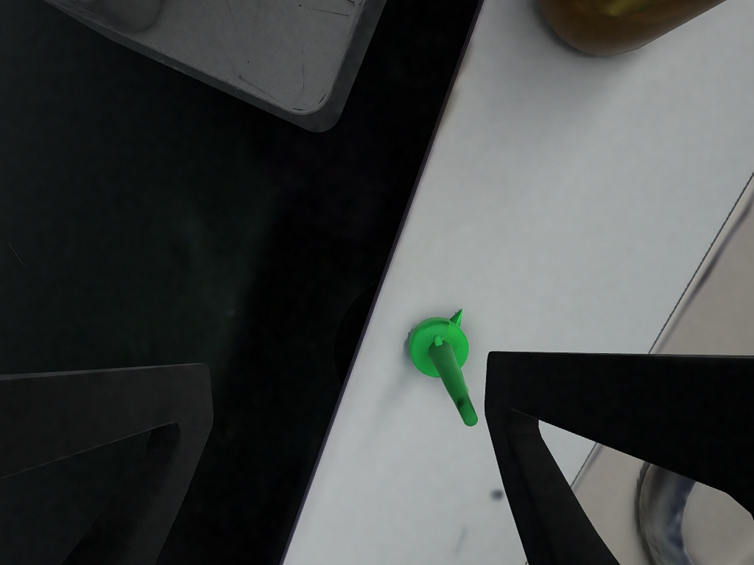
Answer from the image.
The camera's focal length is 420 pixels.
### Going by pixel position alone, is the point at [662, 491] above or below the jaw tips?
below

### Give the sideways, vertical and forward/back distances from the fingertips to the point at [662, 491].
right 14.2 centimetres / down 9.8 centimetres / forward 8.9 centimetres

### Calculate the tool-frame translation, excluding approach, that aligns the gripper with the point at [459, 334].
right 4.4 centimetres / down 2.1 centimetres

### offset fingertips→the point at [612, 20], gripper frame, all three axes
right 8.5 centimetres / up 9.7 centimetres / forward 7.2 centimetres

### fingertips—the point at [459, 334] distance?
10.6 centimetres

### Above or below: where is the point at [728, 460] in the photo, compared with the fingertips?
below

